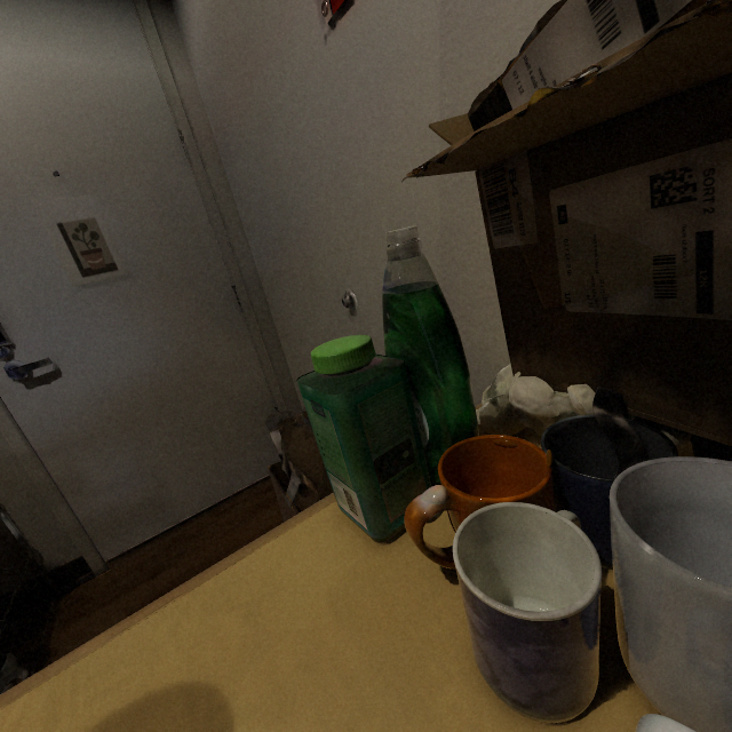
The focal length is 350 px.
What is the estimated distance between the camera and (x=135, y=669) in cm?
29.0

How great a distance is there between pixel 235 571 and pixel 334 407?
0.21 metres

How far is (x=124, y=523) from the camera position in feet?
4.99

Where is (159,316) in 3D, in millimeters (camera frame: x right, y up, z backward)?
(-853, 205, -1464)

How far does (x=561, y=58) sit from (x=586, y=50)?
0.053 ft

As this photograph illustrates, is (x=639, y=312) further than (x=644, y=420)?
No

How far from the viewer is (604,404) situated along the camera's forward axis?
0.29 meters

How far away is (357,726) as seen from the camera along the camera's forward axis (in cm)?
22.4

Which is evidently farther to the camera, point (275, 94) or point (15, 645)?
point (15, 645)

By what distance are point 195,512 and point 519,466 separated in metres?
1.76

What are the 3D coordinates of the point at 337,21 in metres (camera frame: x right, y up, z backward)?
(-0.053, 0.649, -0.667)

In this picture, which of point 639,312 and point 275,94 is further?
point 275,94

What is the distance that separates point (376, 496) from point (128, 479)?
1.59m

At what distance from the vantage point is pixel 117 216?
4.391 ft

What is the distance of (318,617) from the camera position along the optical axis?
11.68 inches

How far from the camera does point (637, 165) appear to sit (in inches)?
8.79

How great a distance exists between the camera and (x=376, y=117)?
674 mm
